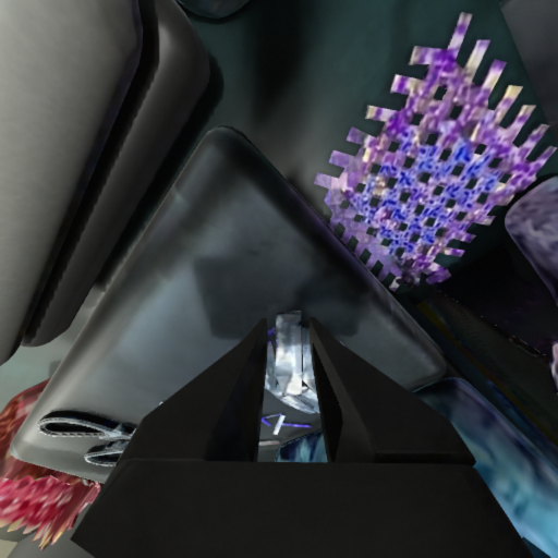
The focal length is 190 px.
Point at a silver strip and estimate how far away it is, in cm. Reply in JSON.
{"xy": [286, 363], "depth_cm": 14.8}
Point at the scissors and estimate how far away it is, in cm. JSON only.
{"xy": [50, 426], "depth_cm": 20.7}
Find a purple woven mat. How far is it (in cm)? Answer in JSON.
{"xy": [440, 63], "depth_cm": 21.4}
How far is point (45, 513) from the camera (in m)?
0.43
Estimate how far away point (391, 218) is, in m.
0.30
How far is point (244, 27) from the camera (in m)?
0.21
